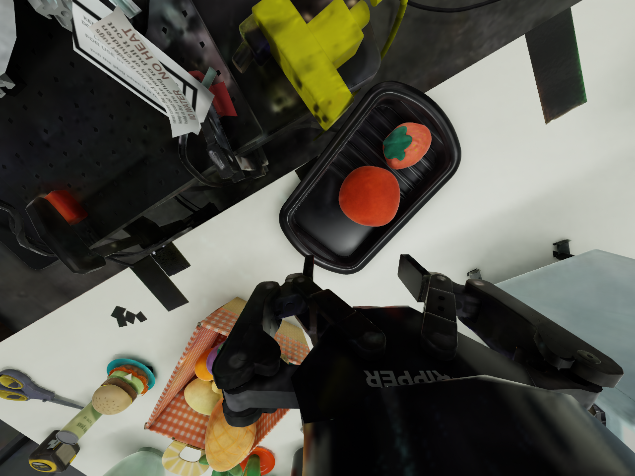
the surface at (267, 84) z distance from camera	0.22 metres
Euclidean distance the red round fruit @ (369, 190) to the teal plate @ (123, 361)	0.58 metres
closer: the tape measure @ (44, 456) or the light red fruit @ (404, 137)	The light red fruit
